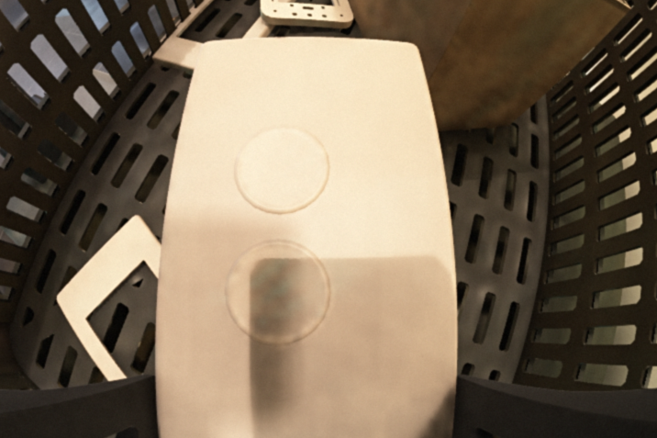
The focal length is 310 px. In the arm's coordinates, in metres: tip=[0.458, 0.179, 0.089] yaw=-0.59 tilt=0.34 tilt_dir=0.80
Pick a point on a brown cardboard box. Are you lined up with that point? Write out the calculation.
Brown cardboard box: at (471, 17)
Where the gripper would land: (294, 352)
Error right in the picture ≈ 0.061 m
Error up in the picture ≈ 0.120 m
Picture right, in the arm's axes = (cos(yaw), sin(yaw)) = (cos(-0.59), sin(-0.59)) = (0.831, -0.556)
Picture up, in the arm's axes = (-sin(yaw), cos(yaw)) = (0.556, 0.831)
Move = error right * picture right + error up * picture up = 0.061 * (0.831, -0.556) + 0.120 * (0.556, 0.831) = (0.117, 0.066) m
Target = tip + move = (0.458, 0.179) + (0.117, 0.066) = (0.575, 0.245) m
Distance to move = sqrt(0.117^2 + 0.066^2) = 0.134 m
Lined up (within 0.02 m)? 0.134 >= 0.02, so no
